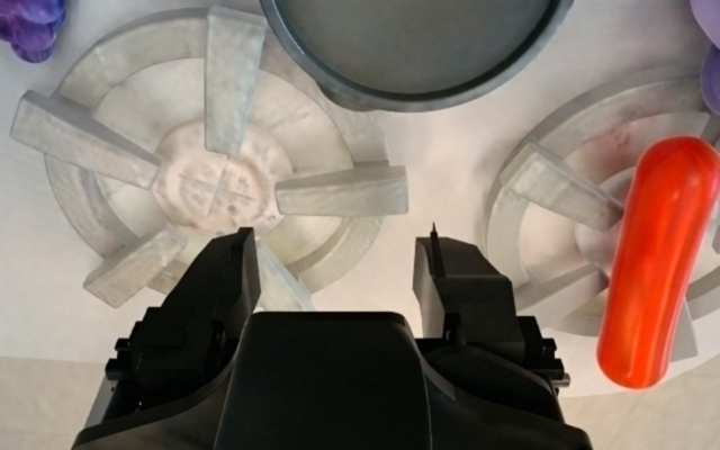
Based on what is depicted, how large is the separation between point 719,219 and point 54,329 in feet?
0.990

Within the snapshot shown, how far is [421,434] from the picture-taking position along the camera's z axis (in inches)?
3.06

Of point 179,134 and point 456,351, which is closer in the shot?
point 456,351

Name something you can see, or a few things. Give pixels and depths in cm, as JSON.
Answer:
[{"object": "red hot dog", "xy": [636, 349], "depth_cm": 23.6}]

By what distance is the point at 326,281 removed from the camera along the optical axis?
10.31 inches

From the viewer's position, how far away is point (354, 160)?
0.739ft

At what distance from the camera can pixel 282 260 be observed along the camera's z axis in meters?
0.266

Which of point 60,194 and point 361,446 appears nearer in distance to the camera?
point 361,446

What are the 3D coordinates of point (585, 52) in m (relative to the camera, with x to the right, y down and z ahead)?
(0.078, -0.060, 0.211)

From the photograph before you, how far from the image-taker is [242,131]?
7.98 inches

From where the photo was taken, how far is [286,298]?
248 millimetres

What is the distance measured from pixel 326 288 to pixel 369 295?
2.0cm

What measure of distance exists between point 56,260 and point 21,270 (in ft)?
0.059

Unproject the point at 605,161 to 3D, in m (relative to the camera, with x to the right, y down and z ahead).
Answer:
(0.094, -0.024, 0.235)

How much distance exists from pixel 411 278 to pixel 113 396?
0.164 meters

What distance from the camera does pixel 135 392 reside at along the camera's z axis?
0.428 ft

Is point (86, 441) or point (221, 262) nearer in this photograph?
point (86, 441)

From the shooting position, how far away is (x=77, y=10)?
7.93 inches
